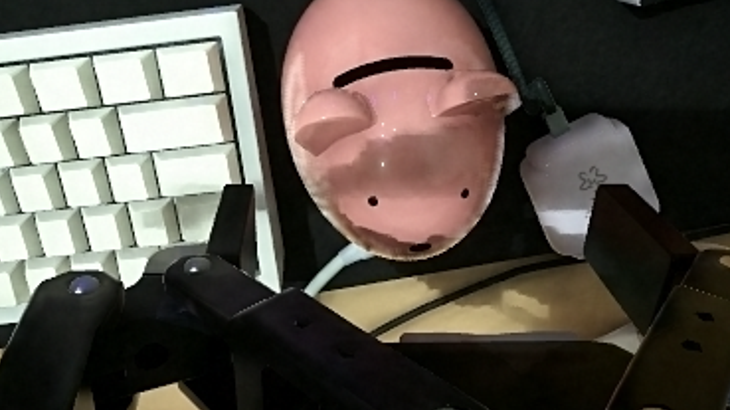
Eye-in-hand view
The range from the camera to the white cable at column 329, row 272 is 0.294 m.
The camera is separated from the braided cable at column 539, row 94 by 0.257 m.
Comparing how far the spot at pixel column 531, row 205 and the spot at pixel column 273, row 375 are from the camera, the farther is the spot at pixel column 531, row 205.
